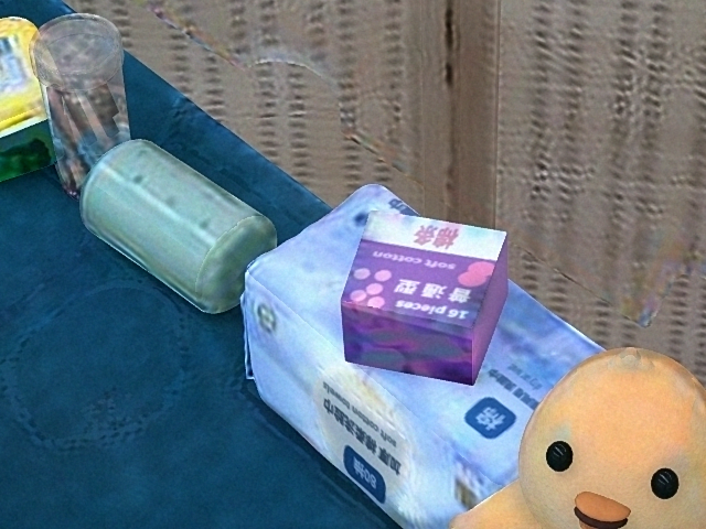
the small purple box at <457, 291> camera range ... 112 centimeters.
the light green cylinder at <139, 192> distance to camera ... 131 centimeters.
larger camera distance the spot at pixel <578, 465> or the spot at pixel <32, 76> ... The spot at pixel <32, 76>.
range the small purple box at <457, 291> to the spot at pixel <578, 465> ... 15 centimeters.
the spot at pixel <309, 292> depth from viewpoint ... 119 centimeters.
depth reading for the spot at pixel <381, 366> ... 115 centimeters.
